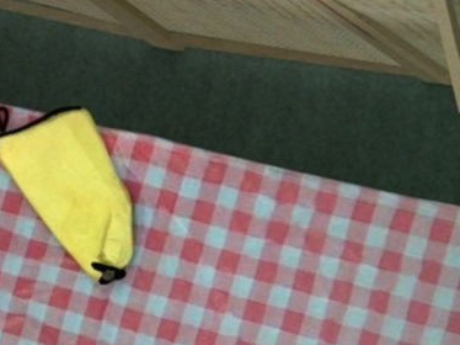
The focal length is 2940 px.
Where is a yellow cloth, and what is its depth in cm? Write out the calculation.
Pixel: (64, 168)
Opposite edges: (35, 211), (109, 156)
Span in the image = sqrt((109 - 35)^2 + (211 - 156)^2) = 92 px
Real span: about 14.2 cm
Depth = focal length * real span / span in the image = 2940 * 14.2 / 92 = 453.8 cm
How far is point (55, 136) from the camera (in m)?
4.515
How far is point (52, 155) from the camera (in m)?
4.513
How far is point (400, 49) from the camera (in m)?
4.793
